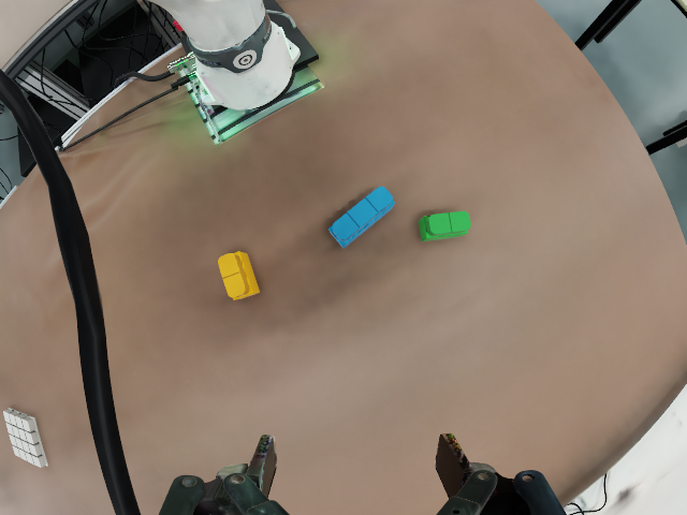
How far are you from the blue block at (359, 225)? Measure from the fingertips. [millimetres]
around 302 millimetres

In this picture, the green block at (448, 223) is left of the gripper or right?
right

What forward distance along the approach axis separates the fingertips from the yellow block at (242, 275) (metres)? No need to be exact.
around 0.27 metres

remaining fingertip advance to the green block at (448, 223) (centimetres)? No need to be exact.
around 27 centimetres

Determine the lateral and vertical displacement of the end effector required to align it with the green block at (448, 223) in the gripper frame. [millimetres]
right by 134 millimetres; up by 136 millimetres

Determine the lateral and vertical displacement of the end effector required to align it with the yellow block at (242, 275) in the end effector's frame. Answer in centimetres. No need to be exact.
left by 14 centimetres; up by 7 centimetres

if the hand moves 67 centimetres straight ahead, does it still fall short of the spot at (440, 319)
no

